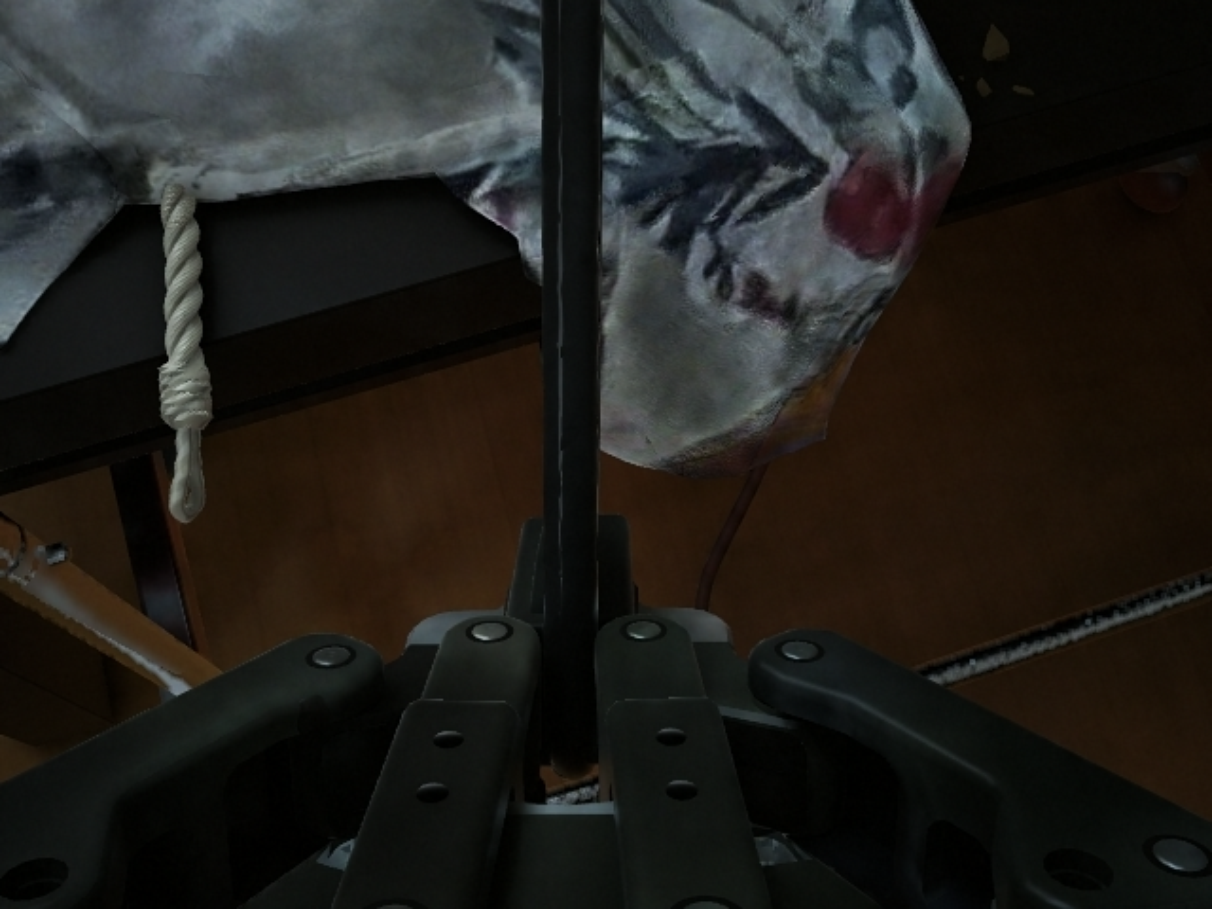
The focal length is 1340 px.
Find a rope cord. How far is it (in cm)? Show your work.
Pixel: (188, 381)
Opposite edges: (172, 183), (193, 518)
Size in pixels = sqrt((193 - 172)^2 + (518 - 183)^2) = 336 px
Actual size ≈ 10.9 cm
Depth = focal length * actual size / size in pixels = 1340 * 10.9 / 336 = 43.5 cm
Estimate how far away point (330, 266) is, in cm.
44.1
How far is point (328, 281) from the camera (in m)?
0.439
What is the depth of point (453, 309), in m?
0.464
